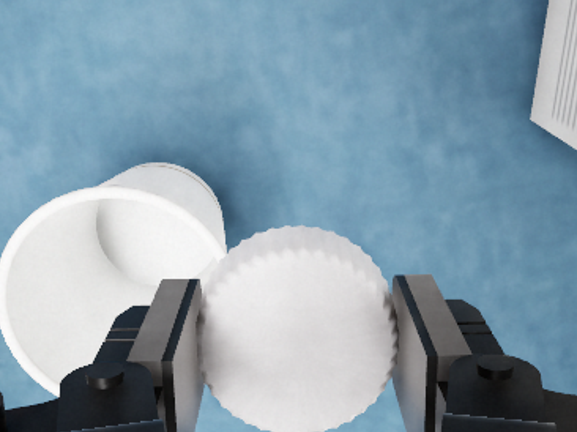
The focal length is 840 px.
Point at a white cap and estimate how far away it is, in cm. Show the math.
Pixel: (306, 361)
Endpoints: (195, 330), (398, 330)
Size in the image = 398 - 195 = 203 px
Real size ≈ 3.5 cm
Depth = focal length × real size / size in the image = 840 × 3.5 / 203 = 14.5 cm
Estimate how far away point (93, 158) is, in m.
0.34
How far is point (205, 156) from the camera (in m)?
0.34
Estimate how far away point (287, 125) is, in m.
0.33
